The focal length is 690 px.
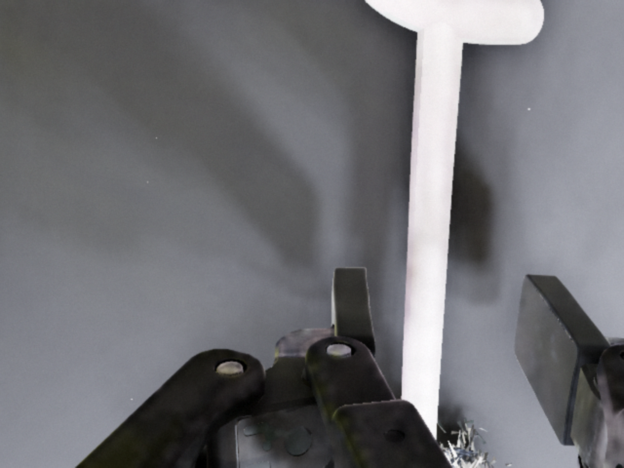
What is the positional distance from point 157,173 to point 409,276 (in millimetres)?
67

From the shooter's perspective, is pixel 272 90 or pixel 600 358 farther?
pixel 272 90

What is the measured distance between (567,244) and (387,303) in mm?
49

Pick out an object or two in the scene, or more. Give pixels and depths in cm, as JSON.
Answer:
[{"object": "scrubber brush", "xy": [426, 326], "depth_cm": 16.1}]

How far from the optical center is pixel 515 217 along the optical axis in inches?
6.89

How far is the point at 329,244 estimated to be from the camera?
6.97 inches

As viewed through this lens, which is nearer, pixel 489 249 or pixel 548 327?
pixel 548 327

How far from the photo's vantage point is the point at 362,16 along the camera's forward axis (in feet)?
0.518

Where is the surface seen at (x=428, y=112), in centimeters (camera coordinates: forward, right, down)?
(14.7, 2.5, -2.6)

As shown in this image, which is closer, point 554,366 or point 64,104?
point 554,366

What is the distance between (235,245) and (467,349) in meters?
0.069

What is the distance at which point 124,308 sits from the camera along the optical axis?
0.183 metres

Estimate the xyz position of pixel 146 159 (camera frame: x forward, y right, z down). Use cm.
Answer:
(16.9, -4.1, -1.8)

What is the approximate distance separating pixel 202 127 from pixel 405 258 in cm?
6.1

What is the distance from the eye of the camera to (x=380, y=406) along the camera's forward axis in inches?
3.90

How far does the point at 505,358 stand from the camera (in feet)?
0.619

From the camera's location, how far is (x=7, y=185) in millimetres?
171

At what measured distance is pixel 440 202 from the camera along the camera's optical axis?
0.153 metres
